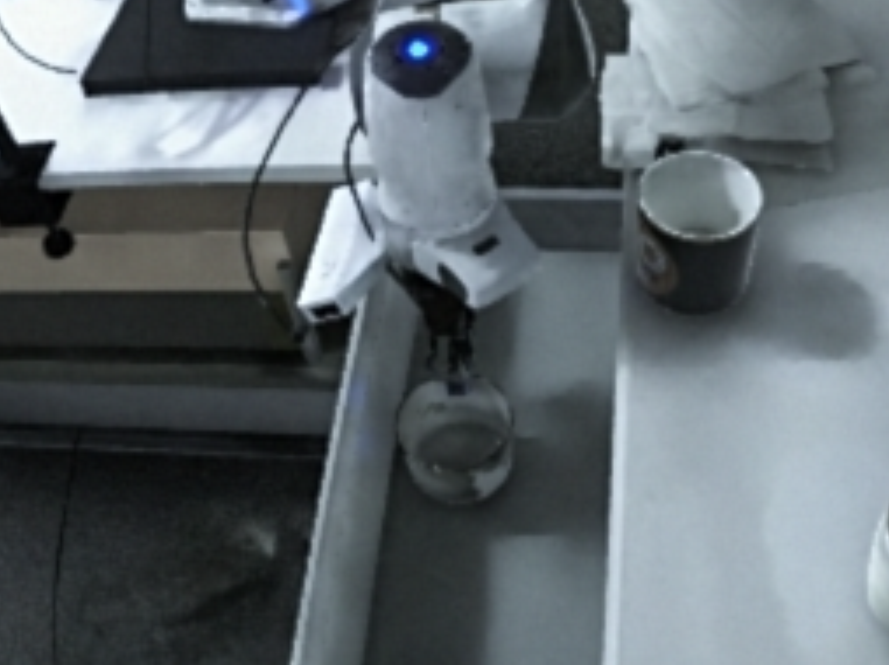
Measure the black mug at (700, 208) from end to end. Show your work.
Real span ≈ 12.5 cm
Opposite edges: (700, 150), (700, 315)
Span in pixels = 315 − 150 = 165 px
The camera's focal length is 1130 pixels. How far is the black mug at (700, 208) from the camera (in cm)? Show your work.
Distance = focal length × real span ÷ span in pixels = 1130 × 12.5 ÷ 165 = 85.6 cm
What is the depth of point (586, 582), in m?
0.958
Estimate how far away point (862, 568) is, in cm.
74.2
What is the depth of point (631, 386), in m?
0.818
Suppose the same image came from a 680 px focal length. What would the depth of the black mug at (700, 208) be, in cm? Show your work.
Distance = focal length × real span ÷ span in pixels = 680 × 12.5 ÷ 165 = 51.5 cm
